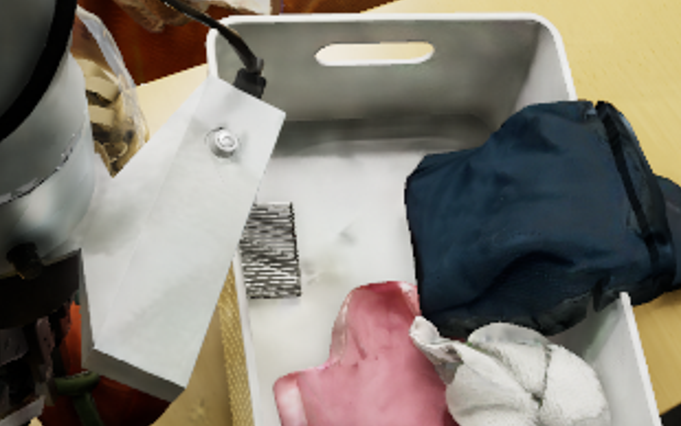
i need the depth for the dark blue cloth at pixel x=616, y=227
(in millimetres)
874
Under 400 millimeters from the camera, pixel x=385, y=380?
No.
Pixel x=280, y=233 — depth? (in millimetres)
1000
Pixel x=464, y=299: more than 1400 millimeters from the lens or not?
No.
Please tell me the depth of pixel x=385, y=323 as seen from the camera. (in millimetres)
948
Judging by depth only, is pixel x=389, y=143 nearer to the viewer than pixel x=146, y=34?
Yes.
